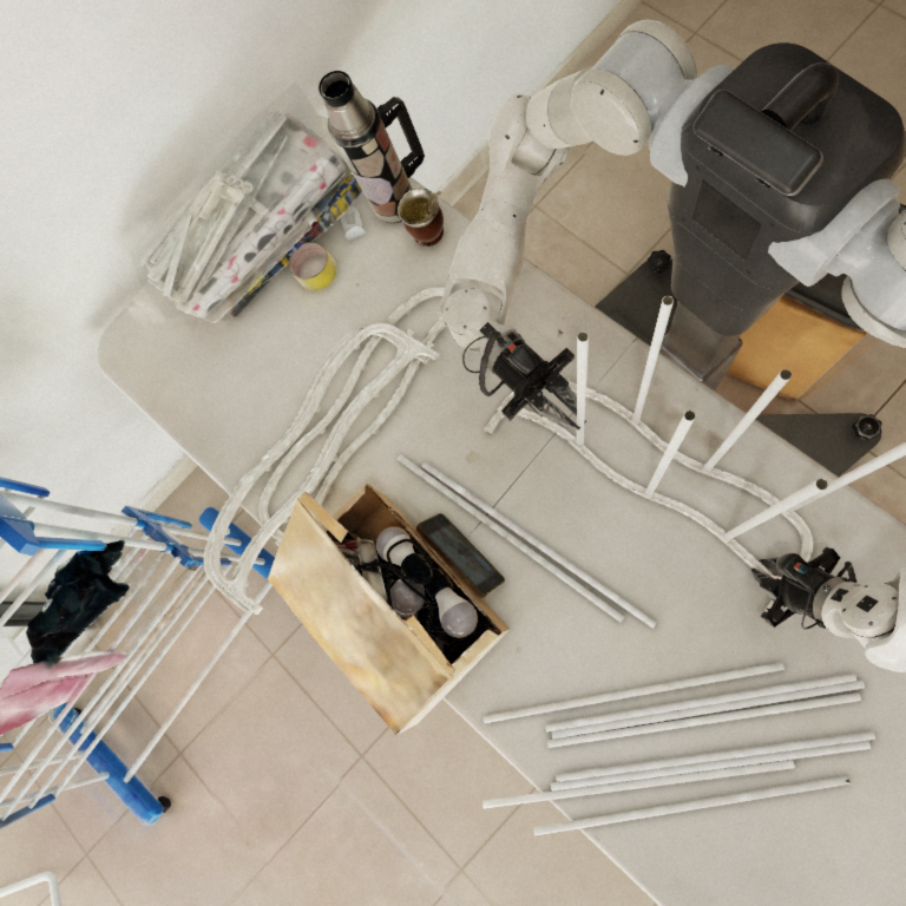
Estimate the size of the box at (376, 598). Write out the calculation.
Physical size ≈ 36.8 cm
Endpoints: (293, 509), (455, 684)
Size in the image = √((455 − 293)² + (684 − 509)²) = 238 px
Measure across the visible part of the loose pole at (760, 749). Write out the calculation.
Physical size ≈ 49.3 cm
Endpoints: (555, 778), (874, 734)
Size in the image = √((874 − 555)² + (778 − 734)²) = 322 px
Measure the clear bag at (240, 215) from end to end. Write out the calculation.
Physical size ≈ 46.1 cm
Endpoints: (153, 303), (323, 133)
Size in the image = √((323 − 153)² + (303 − 133)²) = 240 px
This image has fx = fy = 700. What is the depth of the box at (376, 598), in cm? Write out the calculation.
Depth = focal length × physical size ÷ size in the image = 700 × 36.8 ÷ 238 = 108.2 cm
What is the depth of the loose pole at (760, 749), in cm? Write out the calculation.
Depth = focal length × physical size ÷ size in the image = 700 × 49.3 ÷ 322 = 107.2 cm
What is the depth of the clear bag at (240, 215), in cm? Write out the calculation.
Depth = focal length × physical size ÷ size in the image = 700 × 46.1 ÷ 240 = 134.5 cm
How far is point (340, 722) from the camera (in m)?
1.93
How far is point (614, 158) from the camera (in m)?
2.17
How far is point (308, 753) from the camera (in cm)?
192.9
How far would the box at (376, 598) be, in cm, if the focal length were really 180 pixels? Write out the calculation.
Depth = focal length × physical size ÷ size in the image = 180 × 36.8 ÷ 238 = 27.8 cm
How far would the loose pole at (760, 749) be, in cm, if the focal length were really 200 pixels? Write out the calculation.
Depth = focal length × physical size ÷ size in the image = 200 × 49.3 ÷ 322 = 30.6 cm
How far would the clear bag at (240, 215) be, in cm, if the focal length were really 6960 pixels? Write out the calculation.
Depth = focal length × physical size ÷ size in the image = 6960 × 46.1 ÷ 240 = 1336.9 cm
